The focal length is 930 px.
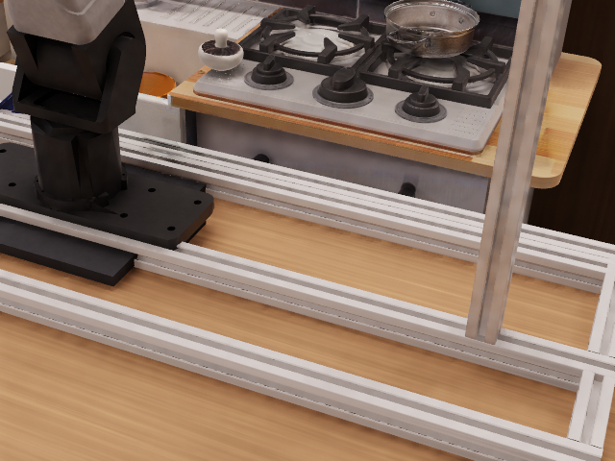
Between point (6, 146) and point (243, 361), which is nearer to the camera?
point (243, 361)

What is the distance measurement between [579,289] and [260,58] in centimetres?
43.6

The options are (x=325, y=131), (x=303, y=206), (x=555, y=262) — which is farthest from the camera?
(x=325, y=131)

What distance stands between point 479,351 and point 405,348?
48 mm

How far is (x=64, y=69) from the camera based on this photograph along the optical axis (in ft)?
2.129

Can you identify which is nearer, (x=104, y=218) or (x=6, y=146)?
(x=104, y=218)

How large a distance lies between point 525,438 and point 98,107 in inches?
14.94

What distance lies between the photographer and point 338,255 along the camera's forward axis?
700mm

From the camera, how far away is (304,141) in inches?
35.92

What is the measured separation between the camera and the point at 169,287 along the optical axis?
660 mm

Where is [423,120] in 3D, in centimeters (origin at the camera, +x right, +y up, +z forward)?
(10.7, 10.2, 85.8)

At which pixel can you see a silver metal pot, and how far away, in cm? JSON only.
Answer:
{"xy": [440, 31], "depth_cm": 99.9}

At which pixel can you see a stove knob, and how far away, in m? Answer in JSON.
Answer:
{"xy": [430, 107], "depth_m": 0.863}

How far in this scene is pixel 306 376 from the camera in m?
0.558

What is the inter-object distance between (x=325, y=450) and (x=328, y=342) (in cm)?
9.6

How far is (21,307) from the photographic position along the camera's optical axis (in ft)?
2.053

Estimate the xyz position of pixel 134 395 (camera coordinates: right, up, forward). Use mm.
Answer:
(-106, -101, 569)

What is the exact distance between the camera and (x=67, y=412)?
1.820ft

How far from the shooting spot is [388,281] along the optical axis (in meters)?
0.675
